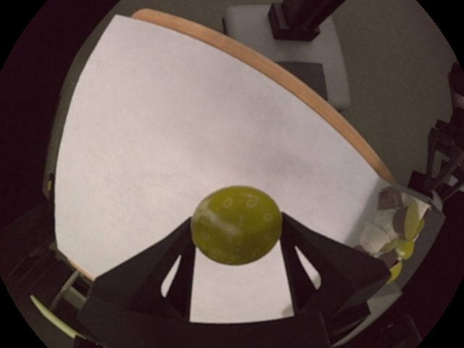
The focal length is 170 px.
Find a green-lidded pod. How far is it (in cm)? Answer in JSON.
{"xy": [236, 238], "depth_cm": 9.8}
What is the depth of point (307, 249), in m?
0.066
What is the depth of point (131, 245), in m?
0.231
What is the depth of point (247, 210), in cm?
9.6
